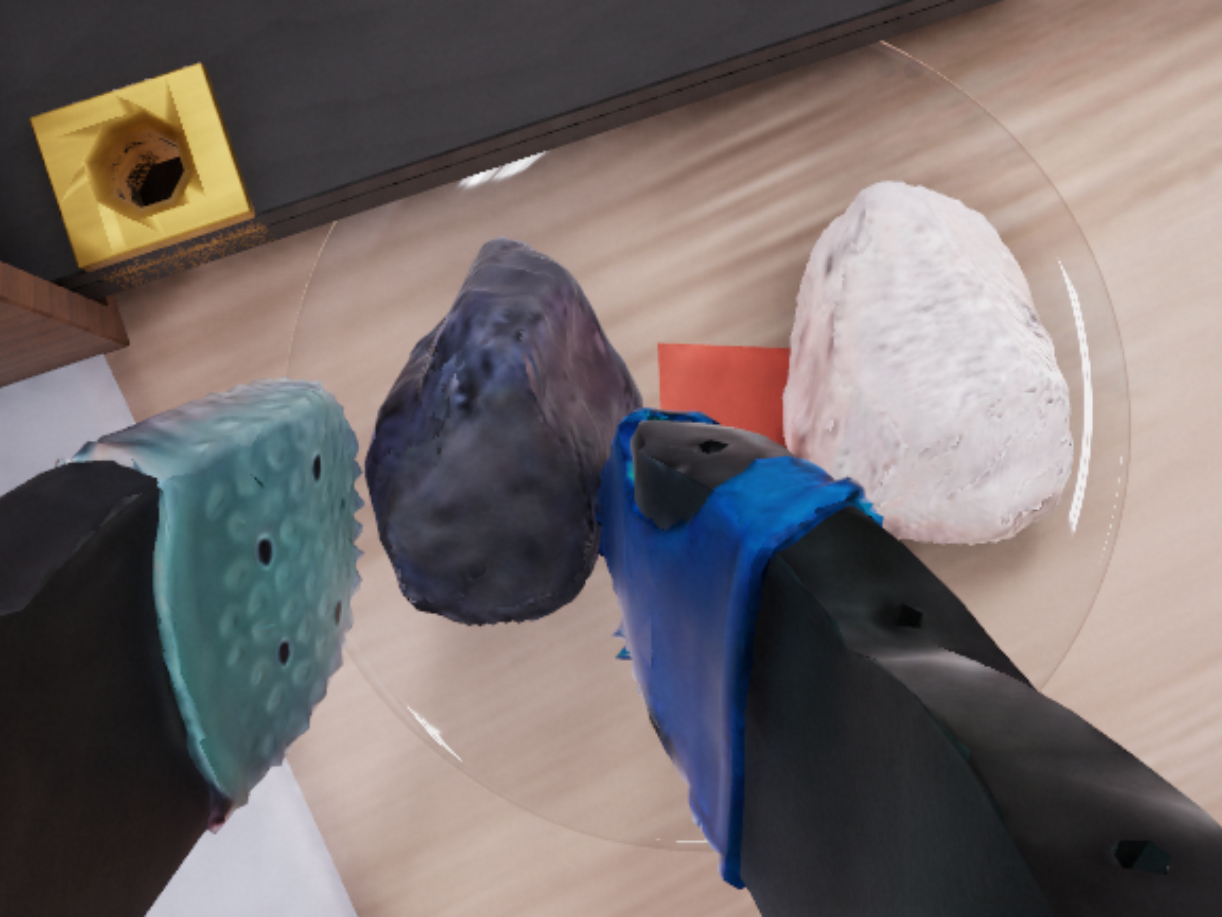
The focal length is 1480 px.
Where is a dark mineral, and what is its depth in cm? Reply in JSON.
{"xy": [535, 446], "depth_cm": 11.5}
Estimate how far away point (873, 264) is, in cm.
15.1
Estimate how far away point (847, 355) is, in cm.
14.9
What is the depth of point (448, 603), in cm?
12.2
